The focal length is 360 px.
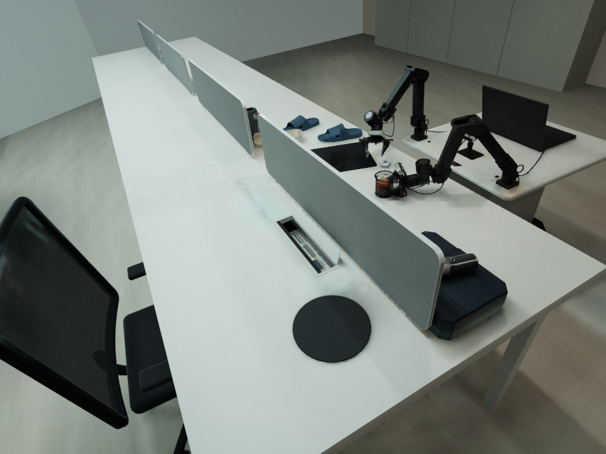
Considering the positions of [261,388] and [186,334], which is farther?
[186,334]

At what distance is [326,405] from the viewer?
95.2 cm

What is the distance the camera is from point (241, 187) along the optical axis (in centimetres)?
185.1

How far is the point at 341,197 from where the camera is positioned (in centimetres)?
123.5

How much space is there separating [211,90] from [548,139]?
6.592 feet

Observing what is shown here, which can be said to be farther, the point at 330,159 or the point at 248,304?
the point at 330,159

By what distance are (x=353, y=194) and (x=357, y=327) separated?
42.4 centimetres

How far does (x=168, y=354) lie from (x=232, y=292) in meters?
0.289

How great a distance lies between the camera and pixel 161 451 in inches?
63.01

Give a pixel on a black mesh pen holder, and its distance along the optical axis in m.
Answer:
(392,180), 1.653 m

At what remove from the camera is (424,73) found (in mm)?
1791

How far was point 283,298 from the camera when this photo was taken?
4.110 ft

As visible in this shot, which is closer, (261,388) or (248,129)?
(261,388)

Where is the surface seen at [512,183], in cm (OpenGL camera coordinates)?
(93.4, 19.4, -159.1)

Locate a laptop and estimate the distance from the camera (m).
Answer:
[508,109], 1.843 m

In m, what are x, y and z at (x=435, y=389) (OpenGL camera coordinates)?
(0.628, -0.771, -1.689)

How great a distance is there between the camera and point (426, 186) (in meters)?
1.693

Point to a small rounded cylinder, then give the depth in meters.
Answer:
(466,265), 1.107 meters

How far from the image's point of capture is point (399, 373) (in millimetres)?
1001

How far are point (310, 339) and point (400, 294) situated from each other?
313 millimetres
